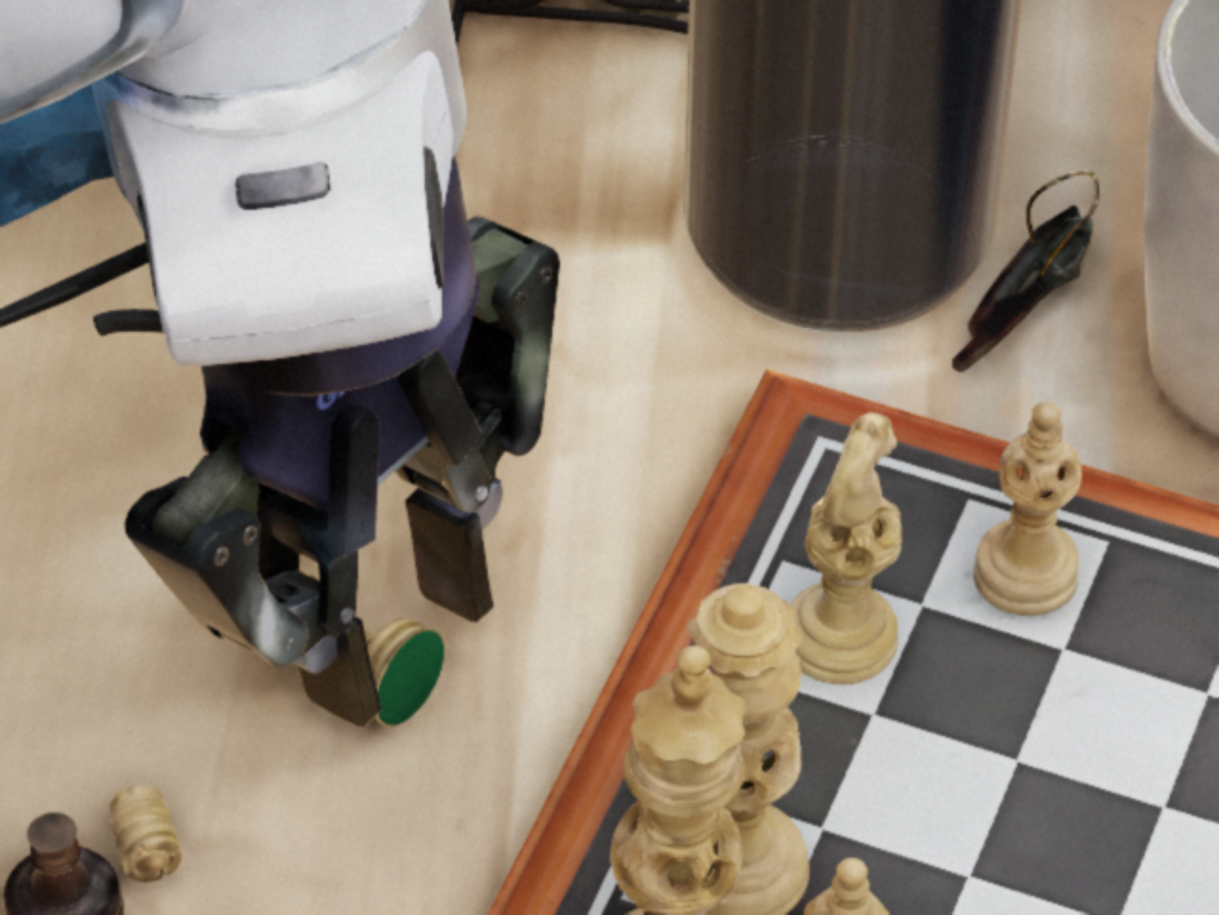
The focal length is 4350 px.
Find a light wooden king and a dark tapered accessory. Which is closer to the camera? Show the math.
Light wooden king: pixel (671, 874), depth ≈ 104.1 cm
Dark tapered accessory: pixel (1067, 254), depth ≈ 126.5 cm
Compare the depths: 104.1 < 126.5
Answer: light wooden king
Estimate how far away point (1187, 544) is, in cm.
117.7
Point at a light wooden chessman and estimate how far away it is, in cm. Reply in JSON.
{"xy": [1019, 548], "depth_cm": 115.2}
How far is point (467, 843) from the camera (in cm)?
113.5
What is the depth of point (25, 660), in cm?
117.5
